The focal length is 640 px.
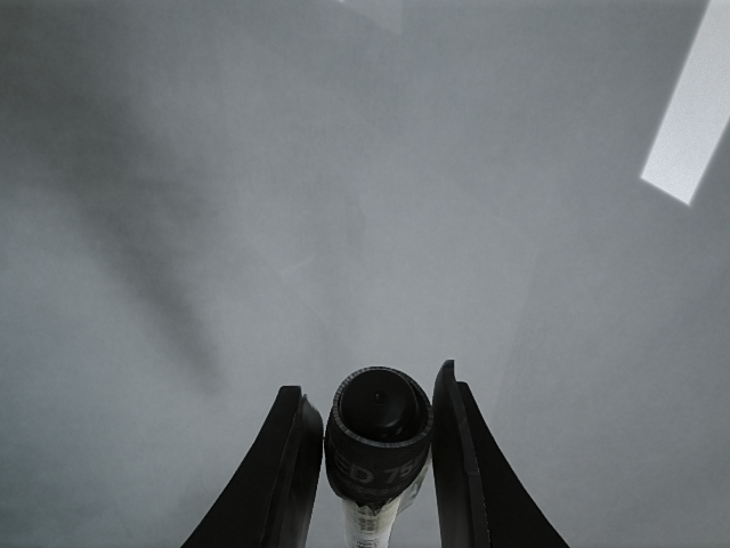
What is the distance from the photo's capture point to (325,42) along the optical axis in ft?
0.522

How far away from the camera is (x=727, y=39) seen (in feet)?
0.564

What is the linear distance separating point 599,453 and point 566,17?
0.239m

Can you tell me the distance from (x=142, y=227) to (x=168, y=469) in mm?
139

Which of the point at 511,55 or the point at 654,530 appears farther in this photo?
the point at 654,530

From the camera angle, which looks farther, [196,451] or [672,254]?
[196,451]

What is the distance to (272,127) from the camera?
0.174 meters

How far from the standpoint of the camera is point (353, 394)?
11.5cm

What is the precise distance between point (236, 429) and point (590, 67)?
19.4cm

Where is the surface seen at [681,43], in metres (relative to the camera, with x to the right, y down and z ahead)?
(0.086, -0.063, 0.171)

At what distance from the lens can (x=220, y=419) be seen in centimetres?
26.4

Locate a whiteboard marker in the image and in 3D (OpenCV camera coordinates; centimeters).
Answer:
(389,458), at (0.4, 3.3, 11.5)

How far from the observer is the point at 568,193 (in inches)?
7.99

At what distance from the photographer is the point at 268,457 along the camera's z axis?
114mm

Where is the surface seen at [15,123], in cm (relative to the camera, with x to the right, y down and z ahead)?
(-8.9, -3.8, 16.4)

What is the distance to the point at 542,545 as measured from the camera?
0.094m

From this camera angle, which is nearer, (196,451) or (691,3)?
(691,3)

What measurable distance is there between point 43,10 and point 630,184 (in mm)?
171
